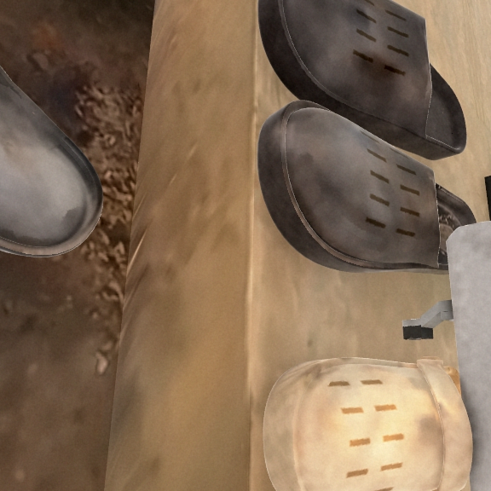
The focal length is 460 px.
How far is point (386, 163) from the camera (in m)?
0.332
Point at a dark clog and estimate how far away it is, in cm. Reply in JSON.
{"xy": [361, 193], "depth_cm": 30.4}
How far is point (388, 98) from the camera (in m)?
0.373
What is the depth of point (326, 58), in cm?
32.5
